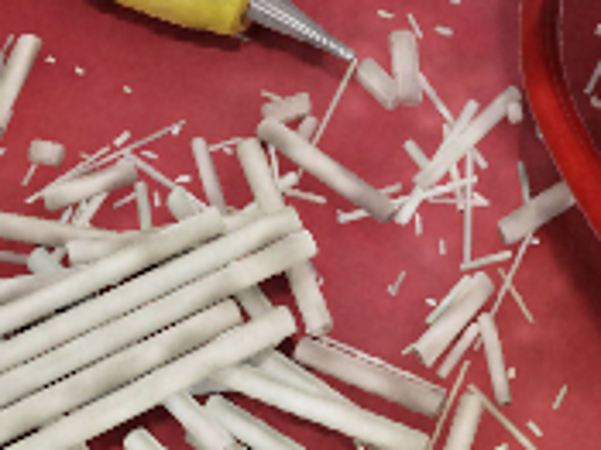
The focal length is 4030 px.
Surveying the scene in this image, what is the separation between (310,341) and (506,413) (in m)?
0.039

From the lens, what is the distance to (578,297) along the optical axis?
77.0 cm

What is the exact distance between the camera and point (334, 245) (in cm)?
77.7

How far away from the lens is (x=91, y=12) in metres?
0.799

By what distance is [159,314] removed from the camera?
0.756 meters

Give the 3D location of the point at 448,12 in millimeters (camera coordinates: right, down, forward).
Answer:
(29, -42, 795)

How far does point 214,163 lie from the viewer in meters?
0.785

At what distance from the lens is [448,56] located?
0.791m

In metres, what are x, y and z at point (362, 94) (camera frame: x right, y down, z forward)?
(0.012, -0.026, 0.789)

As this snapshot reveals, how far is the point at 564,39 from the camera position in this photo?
791 millimetres

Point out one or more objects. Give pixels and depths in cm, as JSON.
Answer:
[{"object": "chopstick", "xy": [39, 448], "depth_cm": 74.8}]

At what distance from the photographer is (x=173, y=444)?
0.763 m
